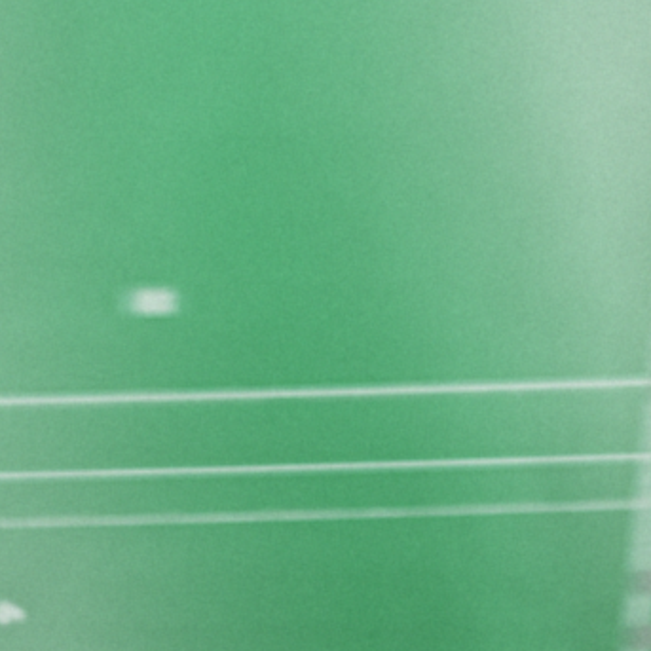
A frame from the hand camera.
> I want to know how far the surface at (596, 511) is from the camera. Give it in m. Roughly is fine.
0.10 m.
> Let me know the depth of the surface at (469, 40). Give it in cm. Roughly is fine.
8 cm.
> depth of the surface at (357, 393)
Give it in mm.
90 mm.
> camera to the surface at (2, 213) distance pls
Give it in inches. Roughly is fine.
3 in.
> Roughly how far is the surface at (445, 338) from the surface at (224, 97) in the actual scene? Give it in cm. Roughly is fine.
2 cm.
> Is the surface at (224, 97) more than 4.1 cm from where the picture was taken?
Yes.
